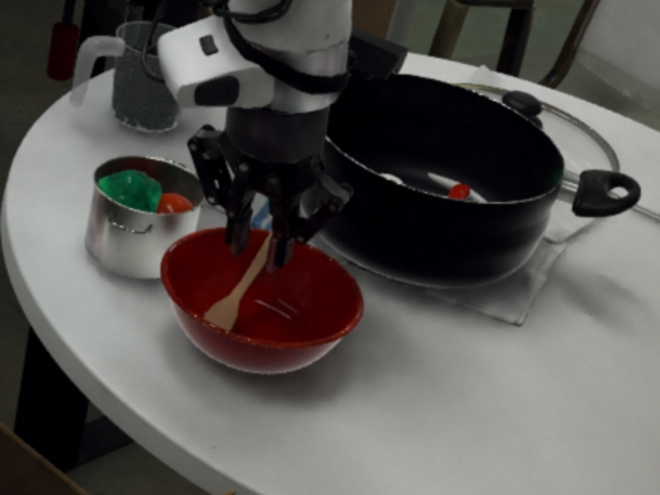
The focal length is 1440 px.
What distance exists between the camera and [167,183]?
124.1 cm

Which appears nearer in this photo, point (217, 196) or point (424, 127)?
point (217, 196)

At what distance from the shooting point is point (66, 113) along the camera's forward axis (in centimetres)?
140.7

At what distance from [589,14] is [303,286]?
5.139 ft

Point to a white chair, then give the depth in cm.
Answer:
(644, 6), 256.0 cm

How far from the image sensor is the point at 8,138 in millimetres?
2750

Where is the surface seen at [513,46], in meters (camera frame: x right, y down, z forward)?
(0.324, -0.354, 2.523)

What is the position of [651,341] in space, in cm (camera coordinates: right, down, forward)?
(29.3, 8.5, 130.0)

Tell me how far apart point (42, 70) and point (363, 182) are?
1934 millimetres

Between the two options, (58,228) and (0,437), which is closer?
(0,437)

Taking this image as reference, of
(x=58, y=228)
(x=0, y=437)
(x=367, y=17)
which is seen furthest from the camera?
(x=367, y=17)

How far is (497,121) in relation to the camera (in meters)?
1.410

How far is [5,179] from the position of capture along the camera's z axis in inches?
103.34

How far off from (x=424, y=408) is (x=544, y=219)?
25.1 centimetres

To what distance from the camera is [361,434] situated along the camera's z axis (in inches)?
42.69

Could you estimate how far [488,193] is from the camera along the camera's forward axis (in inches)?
56.39

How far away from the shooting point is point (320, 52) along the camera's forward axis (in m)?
0.965

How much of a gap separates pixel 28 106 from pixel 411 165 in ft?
5.233
